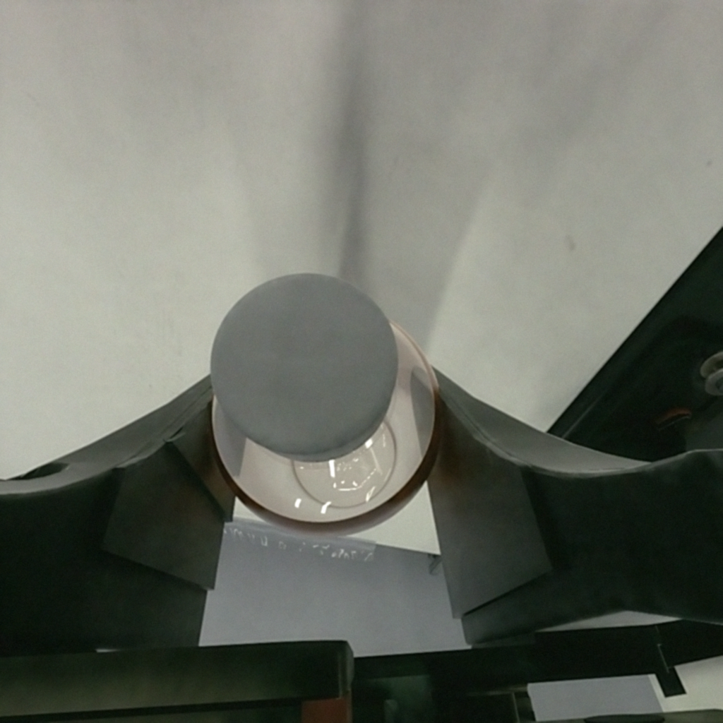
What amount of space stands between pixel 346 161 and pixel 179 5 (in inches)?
3.59

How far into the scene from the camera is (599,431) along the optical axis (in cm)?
32.3

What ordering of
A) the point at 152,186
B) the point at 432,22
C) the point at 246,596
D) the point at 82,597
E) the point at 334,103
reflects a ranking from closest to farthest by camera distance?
the point at 82,597 → the point at 432,22 → the point at 334,103 → the point at 152,186 → the point at 246,596

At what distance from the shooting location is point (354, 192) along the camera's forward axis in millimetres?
236

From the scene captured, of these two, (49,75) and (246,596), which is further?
(246,596)

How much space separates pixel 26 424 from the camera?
14.87 inches

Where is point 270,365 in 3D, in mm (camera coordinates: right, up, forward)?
(-14, -1, 69)

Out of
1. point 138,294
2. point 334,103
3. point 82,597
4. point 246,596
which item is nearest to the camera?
point 82,597

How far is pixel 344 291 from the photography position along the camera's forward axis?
0.239 feet

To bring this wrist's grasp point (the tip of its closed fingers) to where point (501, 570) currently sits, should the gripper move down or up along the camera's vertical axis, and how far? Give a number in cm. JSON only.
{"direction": "down", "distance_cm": 3.7}

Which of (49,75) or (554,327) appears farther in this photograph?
(554,327)

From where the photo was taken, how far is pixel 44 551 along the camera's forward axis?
5.7 centimetres

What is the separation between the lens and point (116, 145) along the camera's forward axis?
0.23 m

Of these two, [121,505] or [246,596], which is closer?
[121,505]

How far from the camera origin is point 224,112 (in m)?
0.21

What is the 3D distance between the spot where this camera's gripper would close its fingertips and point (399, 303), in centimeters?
14.6

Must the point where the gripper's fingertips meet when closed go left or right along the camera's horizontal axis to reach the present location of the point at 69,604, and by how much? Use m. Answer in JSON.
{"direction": "left", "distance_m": 0.030}

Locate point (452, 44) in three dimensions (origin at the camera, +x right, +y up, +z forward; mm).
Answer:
(39, 135, 192)

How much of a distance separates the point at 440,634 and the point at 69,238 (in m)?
0.50

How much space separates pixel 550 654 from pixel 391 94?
8.48 inches

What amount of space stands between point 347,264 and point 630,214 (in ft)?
0.50

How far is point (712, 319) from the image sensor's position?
0.28 m

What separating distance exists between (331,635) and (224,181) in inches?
17.36

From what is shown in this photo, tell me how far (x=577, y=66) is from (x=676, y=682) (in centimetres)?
28.6

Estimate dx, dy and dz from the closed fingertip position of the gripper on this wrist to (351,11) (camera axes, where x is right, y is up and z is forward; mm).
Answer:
(6, 143, 43)

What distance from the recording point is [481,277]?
0.27m

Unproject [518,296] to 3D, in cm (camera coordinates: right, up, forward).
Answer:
(9.5, 3.9, 27.4)
